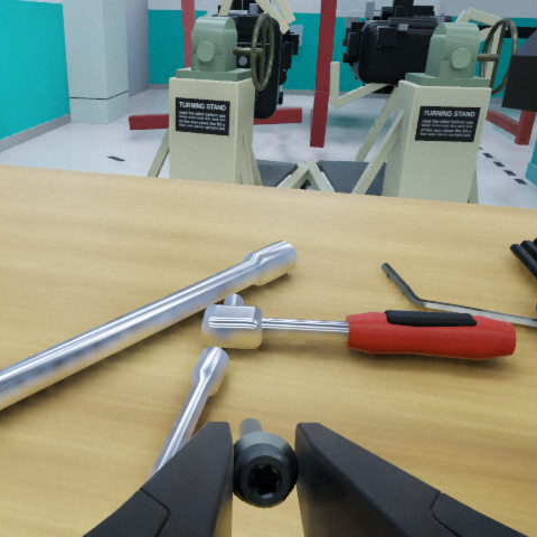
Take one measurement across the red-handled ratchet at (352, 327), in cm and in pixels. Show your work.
True size ≈ 14.7 cm
Endpoints: (203, 319), (515, 336)
Apparent size = √((515 - 203)² + (336 - 319)²) = 312 px
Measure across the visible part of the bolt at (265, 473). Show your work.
True size ≈ 1.3 cm
Endpoints: (264, 508), (267, 431)
Apparent size = √((267 - 264)² + (508 - 431)²) = 77 px
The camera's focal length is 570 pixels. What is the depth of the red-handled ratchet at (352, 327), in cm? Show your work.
Depth = focal length · true size / apparent size = 570 · 14.7 / 312 = 26.9 cm
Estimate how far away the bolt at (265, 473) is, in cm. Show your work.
Depth = focal length · true size / apparent size = 570 · 1.3 / 77 = 9.6 cm
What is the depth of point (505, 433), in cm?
23.0
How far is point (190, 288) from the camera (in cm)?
30.6
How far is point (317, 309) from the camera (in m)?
0.33
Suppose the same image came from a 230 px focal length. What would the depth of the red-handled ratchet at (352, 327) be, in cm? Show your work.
Depth = focal length · true size / apparent size = 230 · 14.7 / 312 = 10.8 cm
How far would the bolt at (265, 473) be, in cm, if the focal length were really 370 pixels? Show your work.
Depth = focal length · true size / apparent size = 370 · 1.3 / 77 = 6.2 cm
